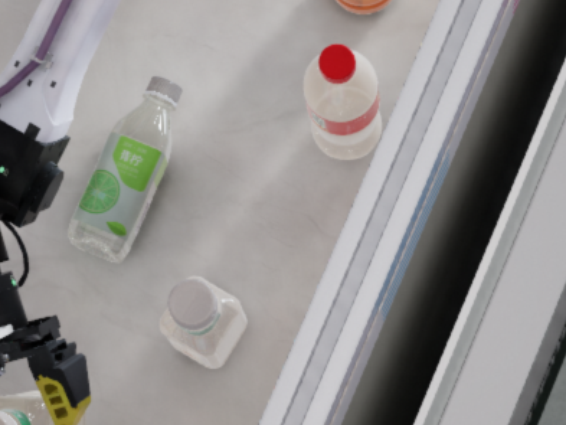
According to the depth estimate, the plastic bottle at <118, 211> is 2.1 m from the camera.
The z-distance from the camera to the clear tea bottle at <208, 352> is 2.0 m.
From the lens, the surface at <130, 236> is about 2.1 m away.
